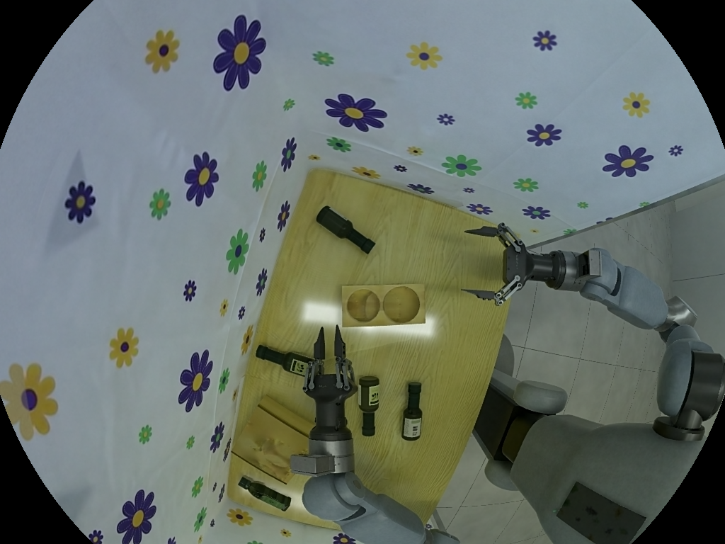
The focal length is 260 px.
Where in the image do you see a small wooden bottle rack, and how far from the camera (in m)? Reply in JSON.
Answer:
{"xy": [398, 304], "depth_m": 0.600}

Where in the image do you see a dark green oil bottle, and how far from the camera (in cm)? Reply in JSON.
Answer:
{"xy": [334, 221], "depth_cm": 57.2}

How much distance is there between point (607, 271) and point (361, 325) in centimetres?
50.7

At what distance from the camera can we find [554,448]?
0.30 meters

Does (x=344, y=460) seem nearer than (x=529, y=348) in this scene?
Yes

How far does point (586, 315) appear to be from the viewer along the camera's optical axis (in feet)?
4.63

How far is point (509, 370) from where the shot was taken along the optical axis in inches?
42.23

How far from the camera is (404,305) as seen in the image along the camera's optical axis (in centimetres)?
60.0

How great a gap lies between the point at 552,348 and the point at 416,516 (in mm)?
1528

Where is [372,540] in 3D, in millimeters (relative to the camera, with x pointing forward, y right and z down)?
(295, 17, 479)

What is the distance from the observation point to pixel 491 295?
0.41 m

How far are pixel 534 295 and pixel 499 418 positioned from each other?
1138mm

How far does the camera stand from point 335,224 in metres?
0.57

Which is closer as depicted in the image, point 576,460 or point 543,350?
point 576,460

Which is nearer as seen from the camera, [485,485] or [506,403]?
[506,403]

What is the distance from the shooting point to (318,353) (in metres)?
0.44

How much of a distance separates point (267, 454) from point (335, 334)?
1.185 ft

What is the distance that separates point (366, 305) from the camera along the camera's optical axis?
0.60 metres

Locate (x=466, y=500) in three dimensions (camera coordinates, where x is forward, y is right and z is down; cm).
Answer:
(121.8, 71.1, 155.5)
